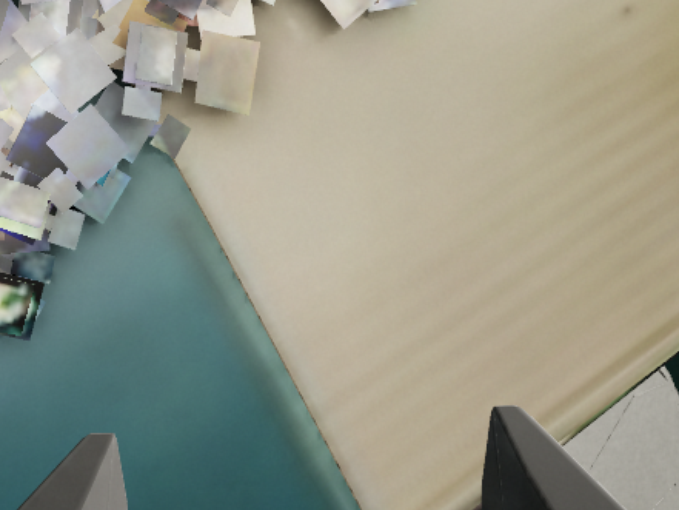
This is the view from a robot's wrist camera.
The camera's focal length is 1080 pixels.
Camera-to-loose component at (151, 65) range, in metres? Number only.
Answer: 0.217
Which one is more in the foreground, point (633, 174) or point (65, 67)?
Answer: point (65, 67)
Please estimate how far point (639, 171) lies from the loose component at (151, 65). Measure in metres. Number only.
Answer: 0.128
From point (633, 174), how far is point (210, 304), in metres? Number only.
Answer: 0.115
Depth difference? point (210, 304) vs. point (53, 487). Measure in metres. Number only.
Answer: 0.133
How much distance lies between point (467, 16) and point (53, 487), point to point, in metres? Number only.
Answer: 0.182
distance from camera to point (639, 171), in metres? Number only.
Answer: 0.275
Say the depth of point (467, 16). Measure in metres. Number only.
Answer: 0.254
